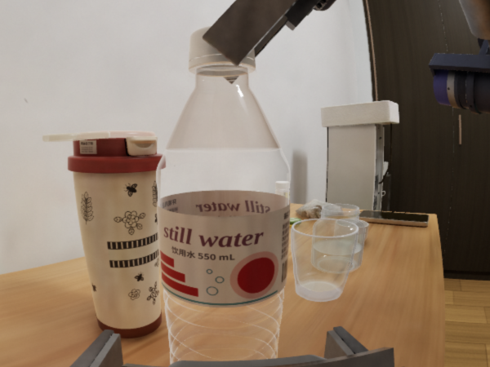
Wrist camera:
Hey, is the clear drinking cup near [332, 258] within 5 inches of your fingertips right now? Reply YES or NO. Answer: NO
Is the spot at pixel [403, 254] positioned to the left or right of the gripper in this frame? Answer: Right
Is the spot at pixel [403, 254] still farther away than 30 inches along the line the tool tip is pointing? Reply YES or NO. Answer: NO
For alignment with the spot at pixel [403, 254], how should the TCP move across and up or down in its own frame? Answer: 11.6 inches to the right, 1.8 inches down
